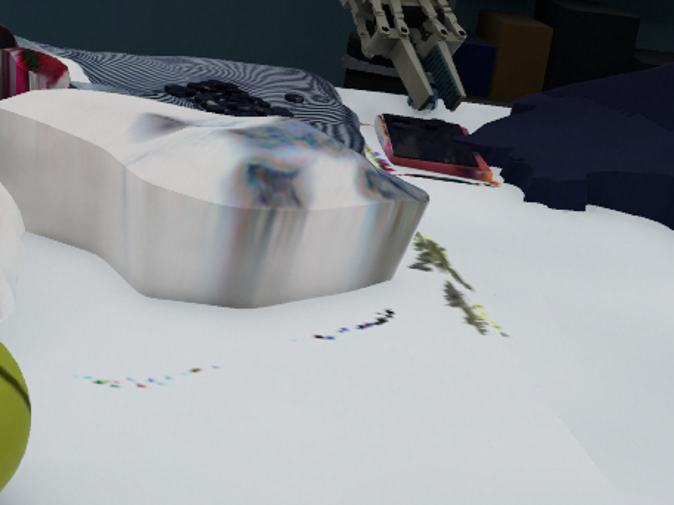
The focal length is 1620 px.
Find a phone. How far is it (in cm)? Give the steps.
Pixel: (393, 142)
Edge pixels: (377, 136), (479, 154)
Size in the image = sqrt((479 - 377)^2 + (154 - 136)^2) = 104 px
Actual size ≈ 7.8 cm
Depth = focal length * actual size / size in the image = 1620 * 7.8 / 104 = 121.5 cm
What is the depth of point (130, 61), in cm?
128.9
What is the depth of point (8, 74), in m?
1.032
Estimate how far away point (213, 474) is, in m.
0.631
